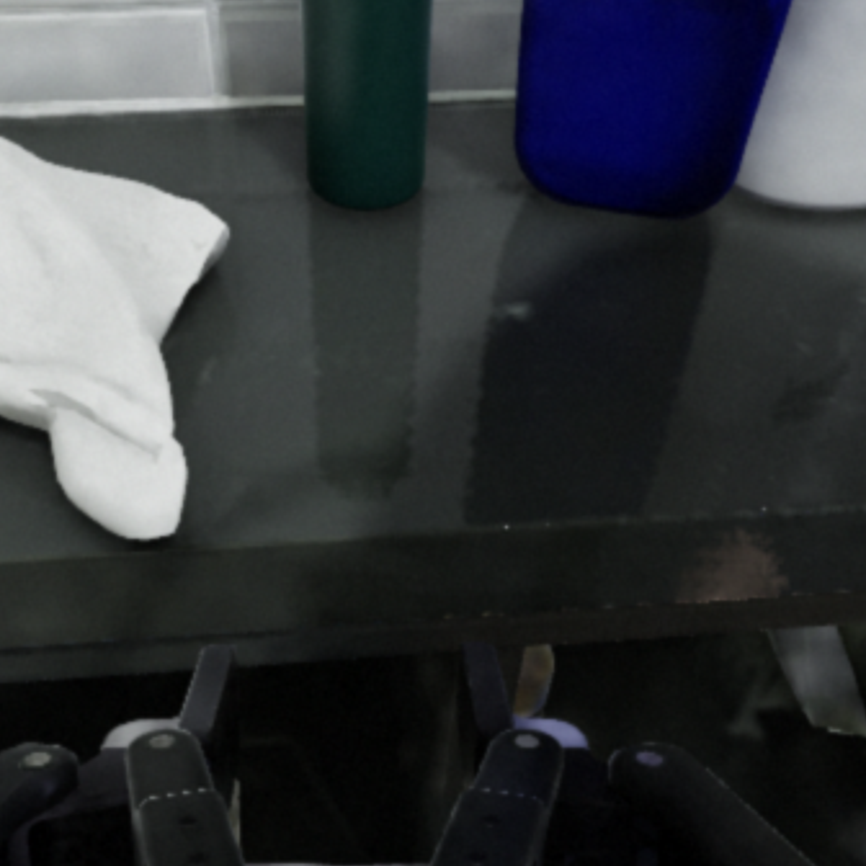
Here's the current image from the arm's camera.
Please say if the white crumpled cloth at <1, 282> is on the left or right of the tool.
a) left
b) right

a)

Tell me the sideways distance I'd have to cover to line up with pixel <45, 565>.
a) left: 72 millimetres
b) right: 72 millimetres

a)

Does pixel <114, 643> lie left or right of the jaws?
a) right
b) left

b)

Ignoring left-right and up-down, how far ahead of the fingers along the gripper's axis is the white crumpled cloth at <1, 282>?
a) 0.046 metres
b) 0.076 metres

b)

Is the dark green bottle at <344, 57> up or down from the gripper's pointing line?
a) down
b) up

b)

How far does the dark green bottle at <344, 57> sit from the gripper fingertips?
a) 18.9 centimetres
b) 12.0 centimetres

a)

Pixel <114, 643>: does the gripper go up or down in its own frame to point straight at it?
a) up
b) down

b)

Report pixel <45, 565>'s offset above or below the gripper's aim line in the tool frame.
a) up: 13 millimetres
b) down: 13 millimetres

a)

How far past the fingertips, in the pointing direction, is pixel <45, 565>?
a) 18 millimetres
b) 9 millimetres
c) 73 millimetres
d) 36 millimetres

d)

